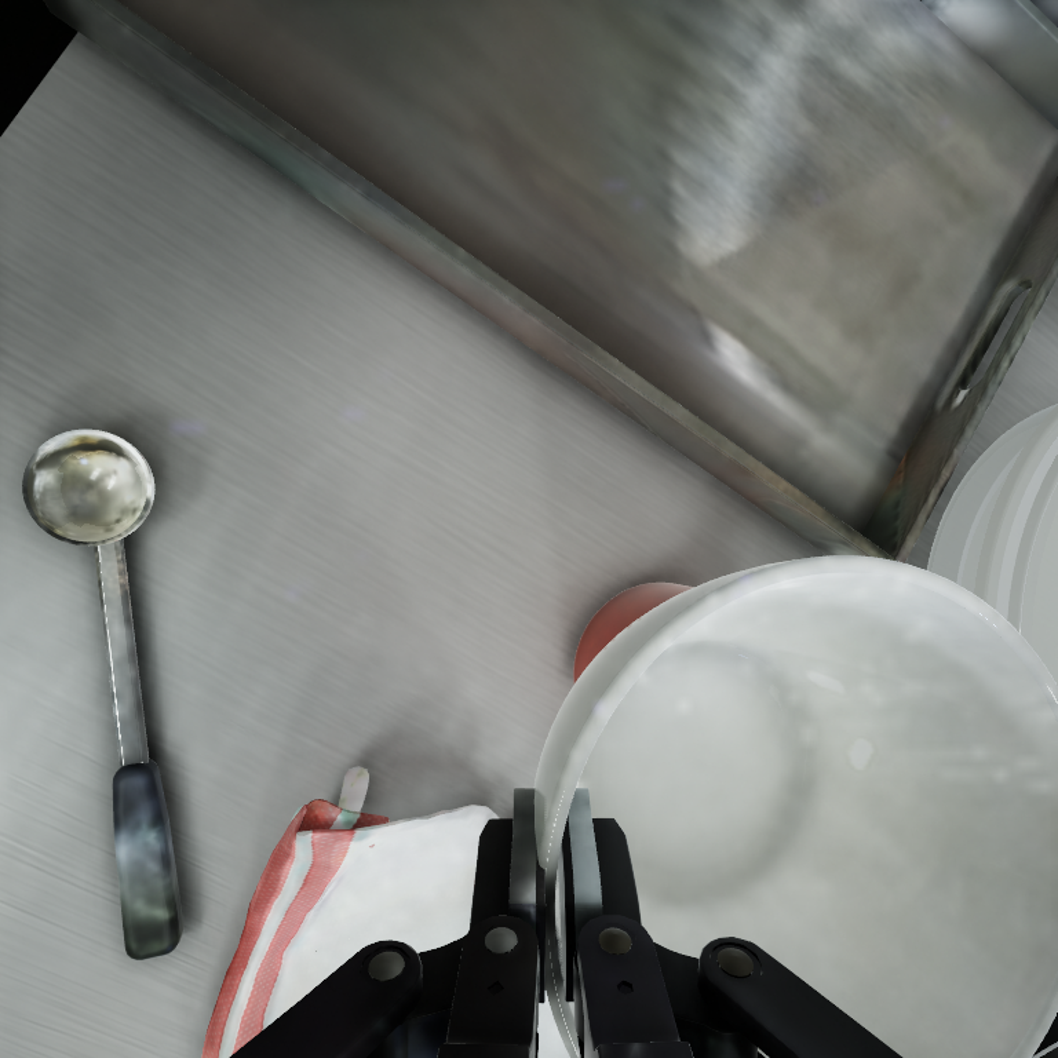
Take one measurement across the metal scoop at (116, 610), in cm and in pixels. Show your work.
Actual size ≈ 18.1 cm
Edge pixels: (75, 429), (179, 888)
Size in pixels = √((179 - 75)² + (888 - 429)²) = 471 px
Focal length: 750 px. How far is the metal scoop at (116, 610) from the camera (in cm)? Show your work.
Distance = focal length · actual size / size in pixels = 750 · 18.1 / 471 = 28.8 cm
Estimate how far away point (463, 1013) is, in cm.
10.9
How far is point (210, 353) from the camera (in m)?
0.299
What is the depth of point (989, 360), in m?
0.388
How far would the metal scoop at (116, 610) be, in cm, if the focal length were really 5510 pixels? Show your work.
Distance = focal length · actual size / size in pixels = 5510 · 18.1 / 471 = 211.7 cm
